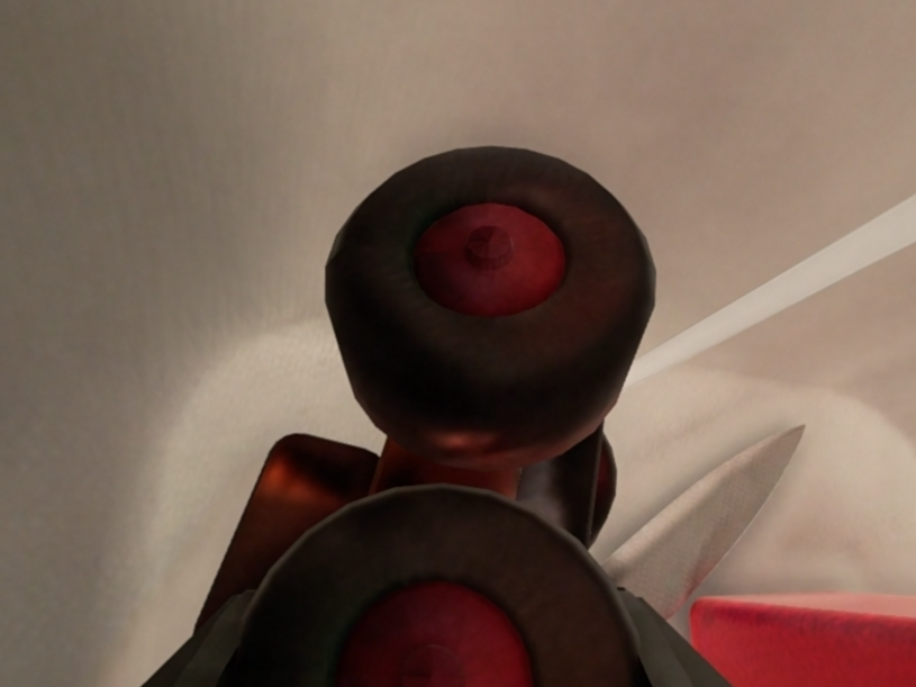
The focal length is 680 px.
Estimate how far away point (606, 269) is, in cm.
7.6
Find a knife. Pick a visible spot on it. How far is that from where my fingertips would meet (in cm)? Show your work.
Where the fingertips would meet: at (436, 609), depth ≈ 7.9 cm
Knife: at (660, 550), depth ≈ 17.8 cm
Ahead = object depth - fingertip depth = 17.8 - 7.9 = 9.9 cm
Right of the fingertips ≈ 5.9 cm
Down from the fingertips ≈ 1.6 cm
Straight-line distance = sqrt(ahead^2 + right^2 + down^2) = sqrt(9.9^2 + 5.9^2 + 1.6^2) = 11.6 cm
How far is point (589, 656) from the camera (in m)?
0.06
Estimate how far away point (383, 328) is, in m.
0.07
